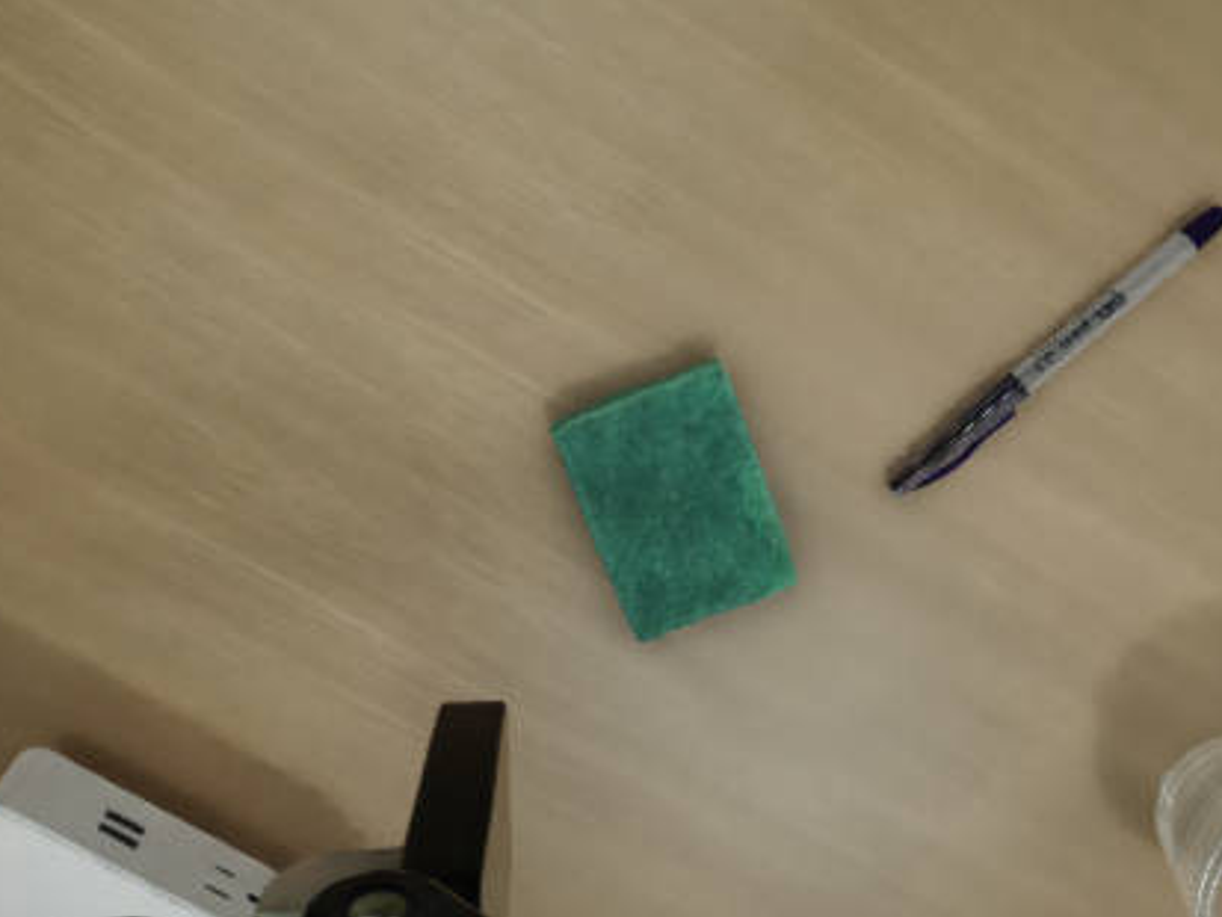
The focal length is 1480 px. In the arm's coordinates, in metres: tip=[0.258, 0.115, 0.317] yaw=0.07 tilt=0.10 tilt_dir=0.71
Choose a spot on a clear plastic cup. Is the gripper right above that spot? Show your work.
Clear plastic cup: pixel (1199, 788)
Spot straight below the gripper: (623, 333)
Gap right in the image ~ 0.200 m
Gap up in the image ~ -0.158 m
Image right, in the arm's axes = (cos(yaw), sin(yaw)) = (cos(0.07), sin(0.07)) = (0.998, 0.070)
Image up, in the arm's axes = (-sin(yaw), cos(yaw)) = (-0.070, 0.998)
Move = gap right * image right + gap up * image up = 0.200 * (0.998, 0.070) + (-0.158) * (-0.070, 0.998) = (0.211, -0.144) m
Target = tip + move = (0.258, 0.115) + (0.211, -0.144) = (0.469, -0.029) m
Length of the move = sqrt(0.211**2 + (-0.144)**2) = 0.255 m
Lined up (within 0.02 m)? 0.255 >= 0.02, so no
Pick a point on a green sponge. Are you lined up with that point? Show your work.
Green sponge: pixel (679, 530)
Spot straight below the gripper: (623, 333)
Gap right in the image ~ 0.017 m
Gap up in the image ~ -0.064 m
Image right, in the arm's axes = (cos(yaw), sin(yaw)) = (cos(0.07), sin(0.07)) = (0.998, 0.070)
Image up, in the arm's axes = (-sin(yaw), cos(yaw)) = (-0.070, 0.998)
Move = gap right * image right + gap up * image up = 0.017 * (0.998, 0.070) + (-0.064) * (-0.070, 0.998) = (0.021, -0.063) m
Target = tip + move = (0.258, 0.115) + (0.021, -0.063) = (0.279, 0.052) m
Length of the move = sqrt(0.021**2 + (-0.063)**2) = 0.066 m
Lined up (within 0.02 m)? 0.066 >= 0.02, so no
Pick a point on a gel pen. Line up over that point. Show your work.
Gel pen: pixel (1196, 241)
Spot straight below the gripper: (623, 333)
Gap right in the image ~ 0.193 m
Gap up in the image ~ 0.031 m
Image right, in the arm's axes = (cos(yaw), sin(yaw)) = (cos(0.07), sin(0.07)) = (0.998, 0.070)
Image up, in the arm's axes = (-sin(yaw), cos(yaw)) = (-0.070, 0.998)
Move = gap right * image right + gap up * image up = 0.193 * (0.998, 0.070) + 0.031 * (-0.070, 0.998) = (0.190, 0.044) m
Target = tip + move = (0.258, 0.115) + (0.190, 0.044) = (0.448, 0.159) m
Length of the move = sqrt(0.190**2 + 0.044**2) = 0.195 m
Lined up before moving (within 0.02 m)? 0.195 >= 0.02, so no
